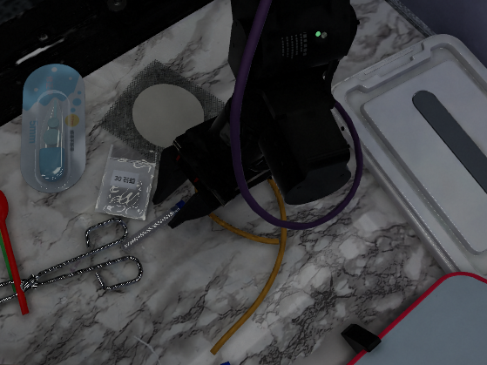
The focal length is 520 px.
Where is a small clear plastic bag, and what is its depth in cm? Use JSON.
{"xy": [125, 189], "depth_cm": 58.6}
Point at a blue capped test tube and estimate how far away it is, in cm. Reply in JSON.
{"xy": [128, 243], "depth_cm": 55.9}
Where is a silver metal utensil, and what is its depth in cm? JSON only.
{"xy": [34, 284], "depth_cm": 54.1}
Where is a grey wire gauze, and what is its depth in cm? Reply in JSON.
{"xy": [152, 120], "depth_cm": 61.8}
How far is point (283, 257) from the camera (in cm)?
57.3
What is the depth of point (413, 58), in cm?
66.5
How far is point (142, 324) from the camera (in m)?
0.538
